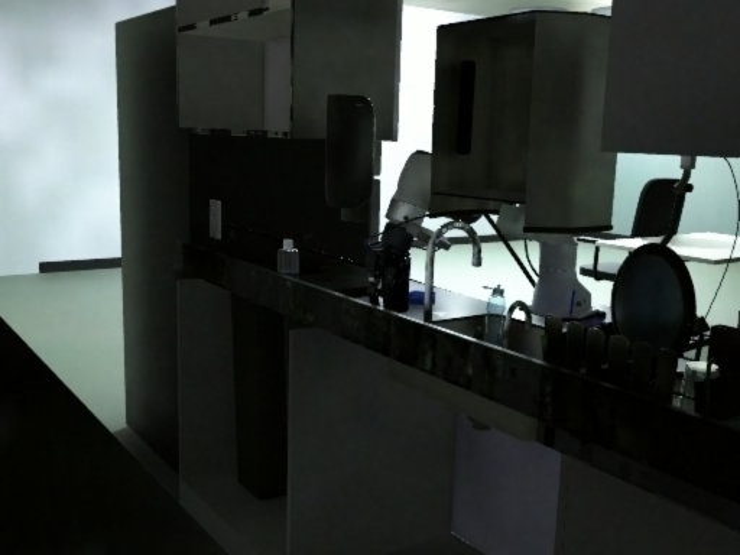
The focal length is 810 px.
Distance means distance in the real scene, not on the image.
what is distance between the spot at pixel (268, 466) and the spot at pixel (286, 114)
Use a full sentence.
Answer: As the crow flies, the spot at pixel (268, 466) to the spot at pixel (286, 114) is 1.18 meters.
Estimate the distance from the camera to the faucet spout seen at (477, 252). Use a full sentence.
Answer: Measured from the camera, the faucet spout seen at (477, 252) is 1.80 meters away.
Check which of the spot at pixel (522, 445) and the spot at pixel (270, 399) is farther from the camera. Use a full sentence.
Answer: Given the spot at pixel (522, 445) and the spot at pixel (270, 399), the farther one from the lens is the spot at pixel (270, 399).
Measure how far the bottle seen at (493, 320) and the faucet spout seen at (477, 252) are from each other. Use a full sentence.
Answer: The estimated distance from the faucet spout seen at (477, 252) to the bottle seen at (493, 320) is 0.32 meters.
